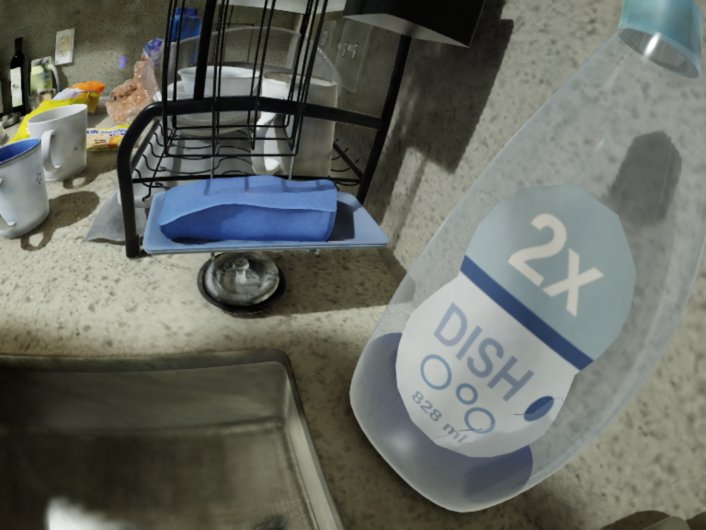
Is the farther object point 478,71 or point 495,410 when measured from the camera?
point 478,71

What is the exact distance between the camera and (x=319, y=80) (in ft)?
0.976

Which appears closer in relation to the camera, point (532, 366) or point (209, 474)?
point (532, 366)

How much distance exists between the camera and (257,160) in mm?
261

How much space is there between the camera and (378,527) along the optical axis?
140 millimetres

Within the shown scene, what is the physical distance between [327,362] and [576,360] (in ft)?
0.594

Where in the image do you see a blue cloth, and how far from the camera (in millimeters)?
[185,213], 181 millimeters

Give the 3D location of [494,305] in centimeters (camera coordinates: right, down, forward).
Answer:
(4.7, 1.4, 9.7)

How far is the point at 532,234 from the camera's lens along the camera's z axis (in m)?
0.083

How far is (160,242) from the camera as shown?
0.182 m

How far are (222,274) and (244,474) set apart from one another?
0.691 feet

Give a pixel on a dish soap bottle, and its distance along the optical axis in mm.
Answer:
(557, 306), 81 mm

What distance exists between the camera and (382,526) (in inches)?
5.55

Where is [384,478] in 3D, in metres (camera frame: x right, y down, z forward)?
(0.020, 0.136, 0.167)

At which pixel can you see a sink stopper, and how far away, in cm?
(227, 288), 25.6 cm

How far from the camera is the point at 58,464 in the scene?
185 mm

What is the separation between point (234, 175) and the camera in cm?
25.7

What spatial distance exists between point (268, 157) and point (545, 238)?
0.891 feet

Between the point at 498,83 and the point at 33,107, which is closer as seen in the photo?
the point at 498,83

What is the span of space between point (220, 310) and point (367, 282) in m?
0.146

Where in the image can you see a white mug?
(66, 129)
